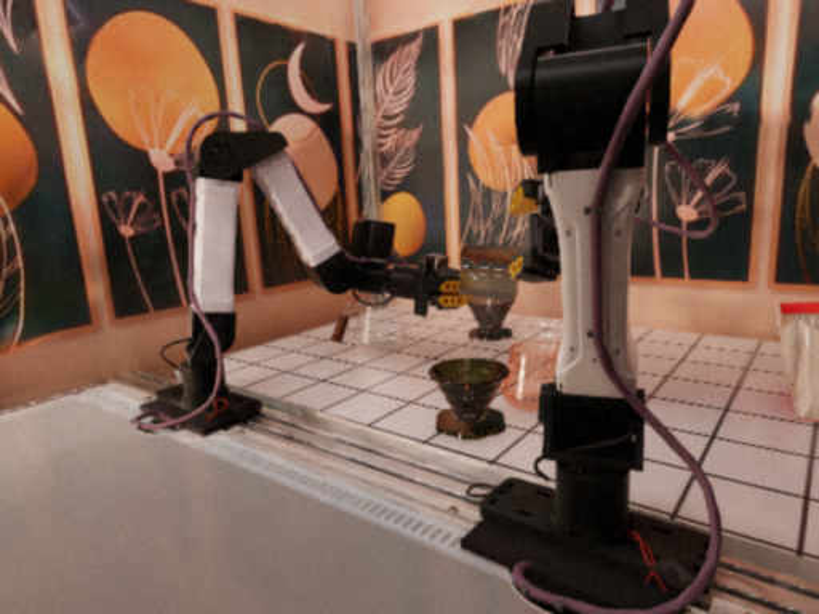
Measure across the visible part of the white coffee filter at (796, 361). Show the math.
Actual size ≈ 12.6 cm
Endpoints: (796, 319), (798, 410)
Size in the image = √((798 - 796)² + (410 - 319)²) = 91 px
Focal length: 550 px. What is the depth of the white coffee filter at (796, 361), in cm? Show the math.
Distance from the camera = focal length · actual size / size in the image = 550 · 12.6 / 91 = 76.2 cm
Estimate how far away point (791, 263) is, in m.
1.02
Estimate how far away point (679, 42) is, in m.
1.06
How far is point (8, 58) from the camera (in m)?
0.88
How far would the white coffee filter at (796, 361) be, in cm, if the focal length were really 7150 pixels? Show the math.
Distance from the camera = focal length · actual size / size in the image = 7150 · 12.6 / 91 = 990.0 cm
